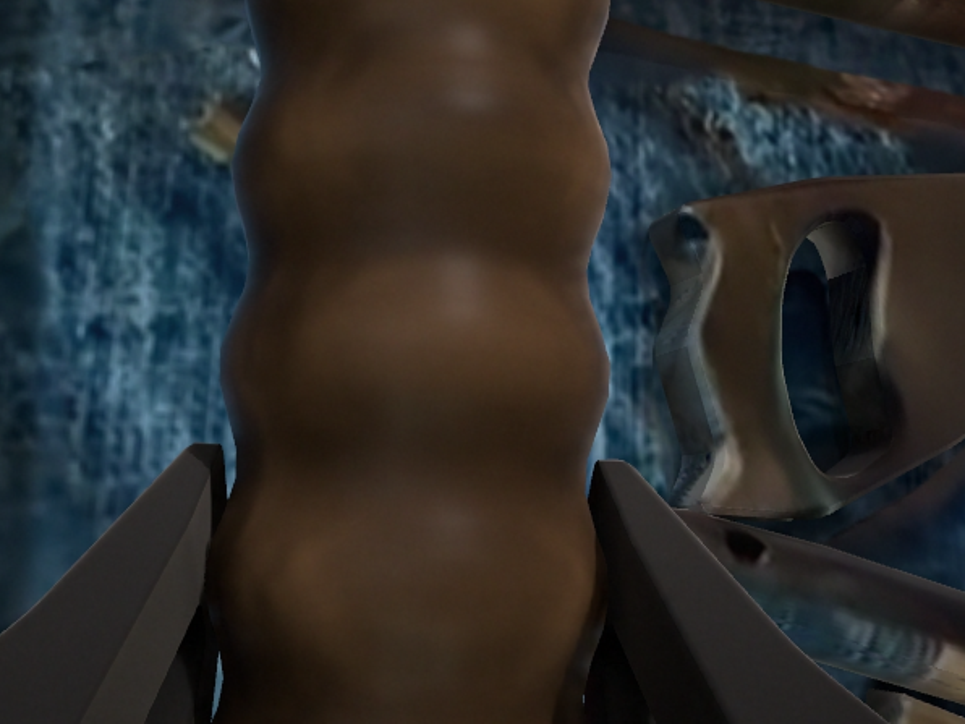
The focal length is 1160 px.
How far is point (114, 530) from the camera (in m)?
0.09
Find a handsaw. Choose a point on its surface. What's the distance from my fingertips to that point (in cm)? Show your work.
Where the fingertips would meet: at (405, 499), depth ≈ 11.1 cm
Handsaw: at (922, 392), depth ≈ 34.5 cm
Ahead = object depth − fingertip depth = 34.5 − 11.1 = 23.4 cm
Right of the fingertips ≈ 16.3 cm
Down from the fingertips ≈ 0.1 cm
Total distance = √(ahead² + right² + down²) = √(23.4² + 16.3² + 0.1²) = 28.5 cm
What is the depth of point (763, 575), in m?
0.31
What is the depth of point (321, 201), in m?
0.09
